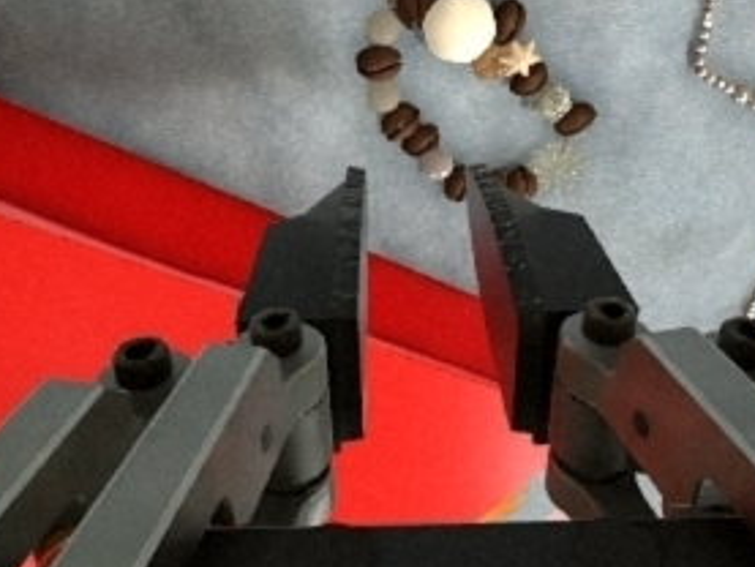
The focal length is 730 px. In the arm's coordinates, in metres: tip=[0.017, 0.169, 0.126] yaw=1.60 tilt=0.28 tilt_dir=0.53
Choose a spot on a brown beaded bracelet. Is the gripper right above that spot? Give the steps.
Brown beaded bracelet: pixel (456, 17)
Spot straight below the gripper: (373, 57)
Error right in the image ≈ 0.019 m
Error up in the image ≈ 0.012 m
Image right, in the arm's axes = (cos(yaw), sin(yaw)) = (cos(1.60), sin(1.60)) = (-0.029, 1.000)
Image up, in the arm's axes = (-sin(yaw), cos(yaw)) = (-1.000, -0.029)
Move = error right × image right + error up × image up = 0.019 × (-0.029, 1.000) + 0.012 × (-1.000, -0.029) = (-0.013, 0.019) m
Goal = tip + move = (0.017, 0.169) + (-0.013, 0.019) = (0.004, 0.188) m
Distance to move = √((-0.013)² + 0.019²) = 0.023 m
Lined up (within 0.02 m)? 0.023 ≥ 0.02, so no
